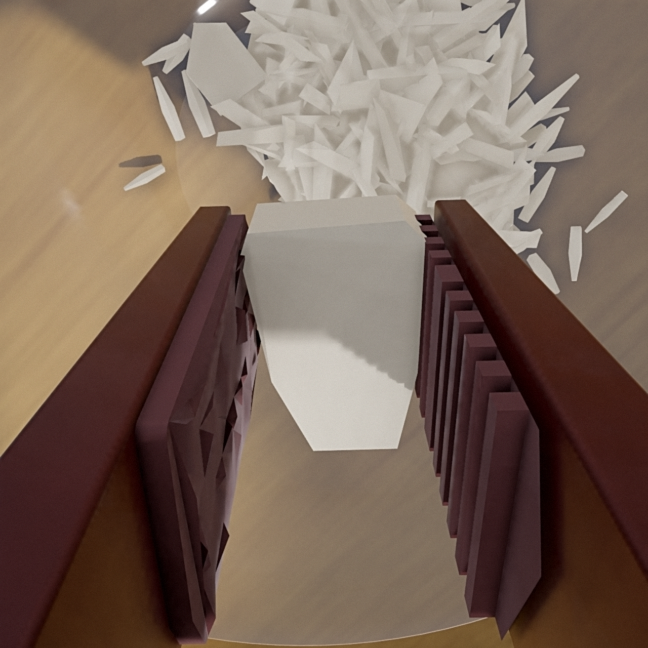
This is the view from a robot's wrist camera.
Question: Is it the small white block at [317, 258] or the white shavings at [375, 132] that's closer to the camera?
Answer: small white block

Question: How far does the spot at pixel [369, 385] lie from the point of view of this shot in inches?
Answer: 2.9

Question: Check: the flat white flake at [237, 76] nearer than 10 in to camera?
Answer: yes

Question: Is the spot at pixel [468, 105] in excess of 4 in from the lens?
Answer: yes

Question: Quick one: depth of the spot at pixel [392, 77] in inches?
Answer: 5.4

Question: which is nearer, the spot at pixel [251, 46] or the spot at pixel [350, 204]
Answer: spot at pixel [350, 204]

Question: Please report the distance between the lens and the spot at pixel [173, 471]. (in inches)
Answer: 1.5

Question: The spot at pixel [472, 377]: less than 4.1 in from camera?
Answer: yes

